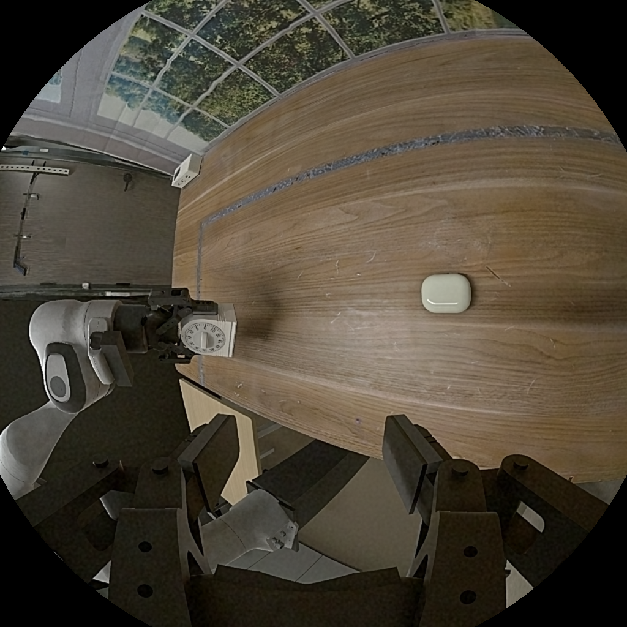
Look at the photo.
Q: In which direction and by how much should the end effector translate sideways to align with the white timer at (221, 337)?
A: left by 13.9 centimetres
Q: In which direction and by how much should the end effector translate sideways to align with the small white case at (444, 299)?
A: right by 15.0 centimetres
Q: In which direction and by how much should the end effector translate sideways to align with the surface at (350, 336)?
A: right by 5.5 centimetres
